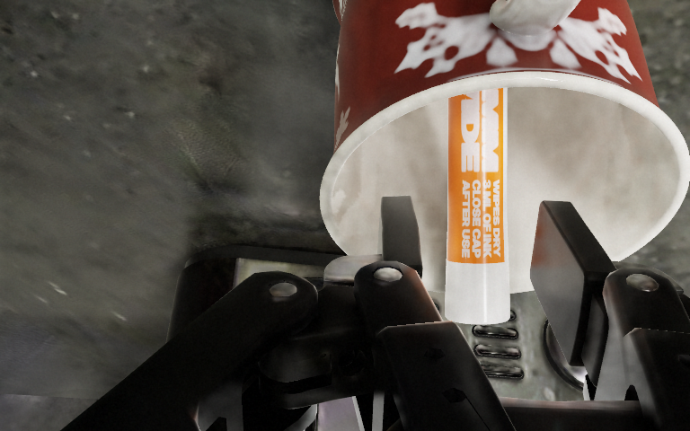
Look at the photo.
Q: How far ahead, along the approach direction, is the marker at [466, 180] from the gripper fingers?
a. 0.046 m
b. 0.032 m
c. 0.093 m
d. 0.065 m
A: b.
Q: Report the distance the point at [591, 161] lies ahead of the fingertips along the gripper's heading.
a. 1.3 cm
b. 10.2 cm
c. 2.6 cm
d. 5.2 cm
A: d.
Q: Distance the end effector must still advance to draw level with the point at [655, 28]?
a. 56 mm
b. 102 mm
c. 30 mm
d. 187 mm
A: b.
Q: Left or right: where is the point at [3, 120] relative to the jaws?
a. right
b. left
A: b.
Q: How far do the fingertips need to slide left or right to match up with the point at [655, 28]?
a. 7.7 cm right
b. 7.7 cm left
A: a.
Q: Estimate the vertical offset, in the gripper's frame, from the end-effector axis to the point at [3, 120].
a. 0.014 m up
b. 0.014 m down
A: b.
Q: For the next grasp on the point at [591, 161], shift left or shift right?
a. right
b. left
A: a.
